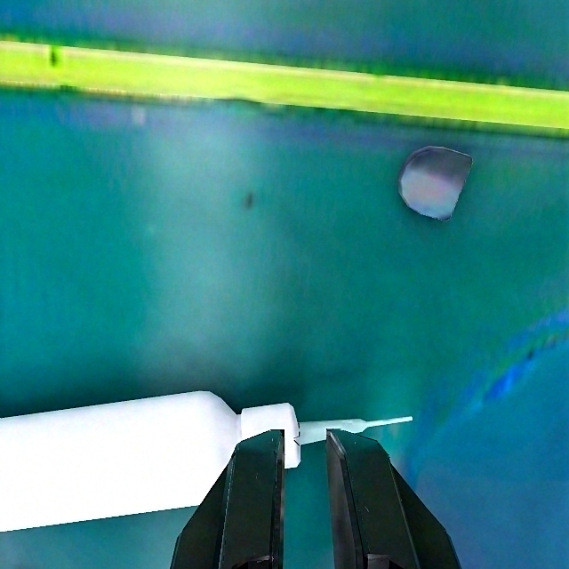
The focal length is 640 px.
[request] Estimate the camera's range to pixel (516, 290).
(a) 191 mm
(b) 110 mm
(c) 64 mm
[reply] a
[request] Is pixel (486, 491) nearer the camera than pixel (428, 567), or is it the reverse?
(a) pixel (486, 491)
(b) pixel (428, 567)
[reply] b
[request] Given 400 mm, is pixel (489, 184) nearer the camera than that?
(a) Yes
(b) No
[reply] a
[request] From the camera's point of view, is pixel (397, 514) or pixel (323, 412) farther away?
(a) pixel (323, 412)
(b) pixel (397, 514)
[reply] a
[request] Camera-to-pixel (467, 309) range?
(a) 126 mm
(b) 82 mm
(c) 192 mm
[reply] c
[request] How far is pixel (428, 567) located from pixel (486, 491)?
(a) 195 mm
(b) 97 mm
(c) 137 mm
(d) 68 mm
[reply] c
